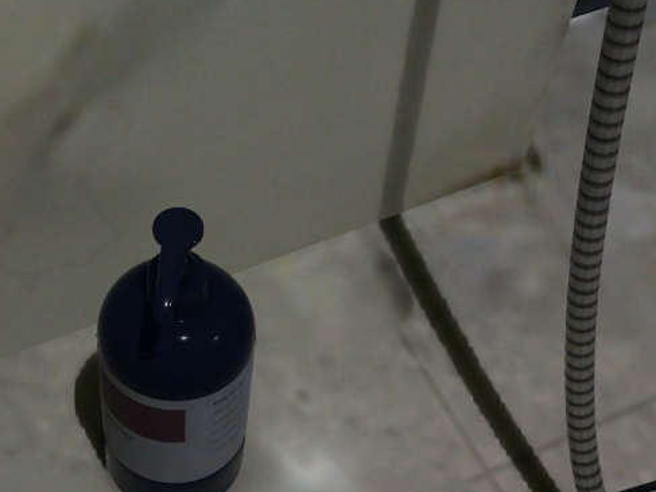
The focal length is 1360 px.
- For the log: distance between the pump bottle @ (185, 379) and the silver shower hose @ (581, 330) in cm?
- 17.5 cm
- For the log: distance between the spot at pixel (577, 380) and the spot at pixel (356, 290) in cm?
- 19.1 cm
- For the log: distance between the spot at pixel (404, 391) and the spot at pixel (546, 461) in cm?
- 8.4 cm
- For the log: distance between the spot at pixel (45, 445) and the spot at pixel (297, 254) in cm?
- 18.5 cm
- Let me know the depth of the spot at pixel (45, 445). Answer in cm.
- 70.5 cm
- Let me know whether the pump bottle @ (185, 379) is farther from the camera than 86 cm. Return a boolean.
- False
- The silver shower hose @ (581, 330): less than 28 cm from camera? Return a boolean.
- False
- For this image, is the spot at pixel (297, 254) less than 200 cm away from the camera? Return a boolean.
- True
